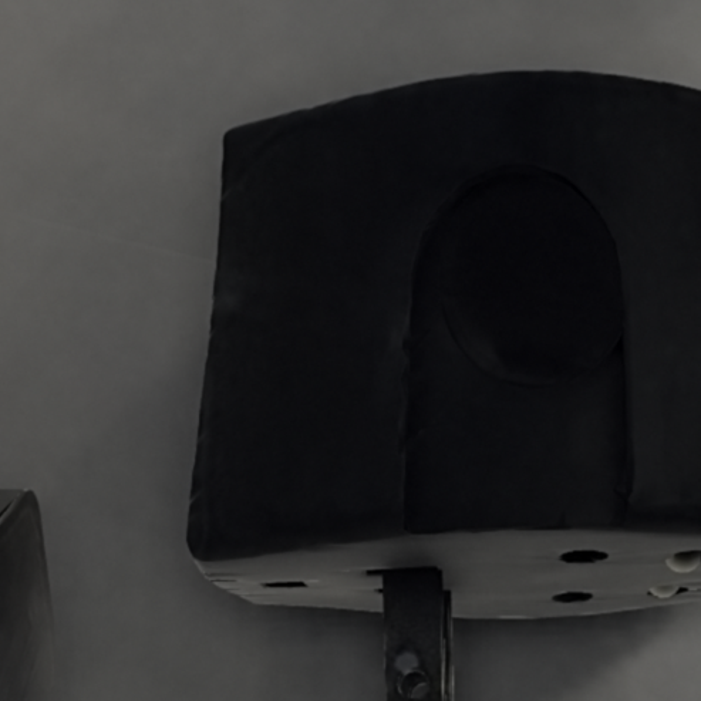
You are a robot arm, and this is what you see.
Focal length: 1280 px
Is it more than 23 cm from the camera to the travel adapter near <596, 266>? No
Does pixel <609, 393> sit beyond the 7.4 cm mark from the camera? Yes
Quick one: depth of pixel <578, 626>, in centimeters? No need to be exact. 17 cm
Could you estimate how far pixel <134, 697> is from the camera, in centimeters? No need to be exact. 17 cm
